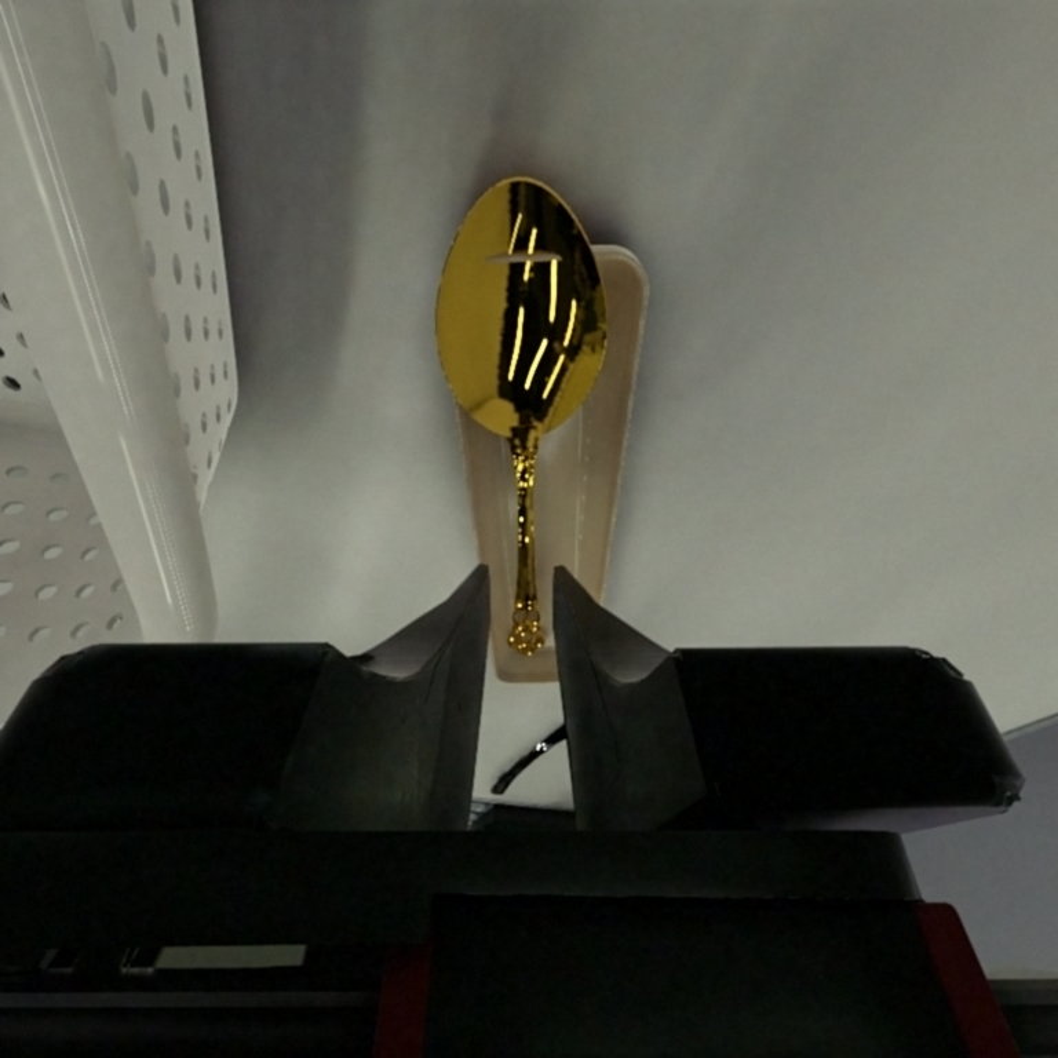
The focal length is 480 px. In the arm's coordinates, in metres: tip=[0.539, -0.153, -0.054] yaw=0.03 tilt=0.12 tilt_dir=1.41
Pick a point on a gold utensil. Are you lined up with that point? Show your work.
Gold utensil: pixel (515, 367)
Where the gripper would land: (518, 515)
Error right in the image ≈ 0.000 m
Error up in the image ≈ 0.046 m
Image right, in the arm's axes = (cos(yaw), sin(yaw)) = (cos(0.03), sin(0.03)) = (1.000, 0.030)
Image up, in the arm's axes = (-sin(yaw), cos(yaw)) = (-0.030, 1.000)
Move = error right × image right + error up × image up = 0.000 × (1.000, 0.030) + 0.046 × (-0.030, 1.000) = (-0.001, 0.046) m
Target = tip + move = (0.539, -0.153) + (-0.001, 0.046) = (0.538, -0.107) m
Distance to move = √((-0.001)² + 0.046²) = 0.046 m
Lined up (within 0.02 m)? 0.046 ≥ 0.02, so no
